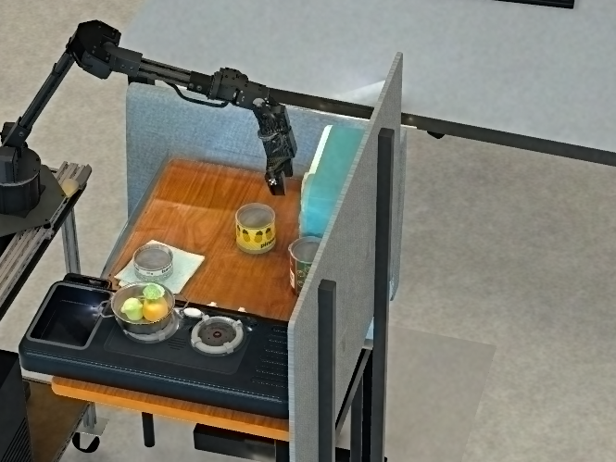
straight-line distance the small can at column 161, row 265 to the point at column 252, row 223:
0.17 m.
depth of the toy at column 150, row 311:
3.11 m.
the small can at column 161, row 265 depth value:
3.27 m.
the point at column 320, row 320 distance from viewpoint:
2.90 m.
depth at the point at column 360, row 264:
3.18 m.
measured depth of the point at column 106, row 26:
3.17 m.
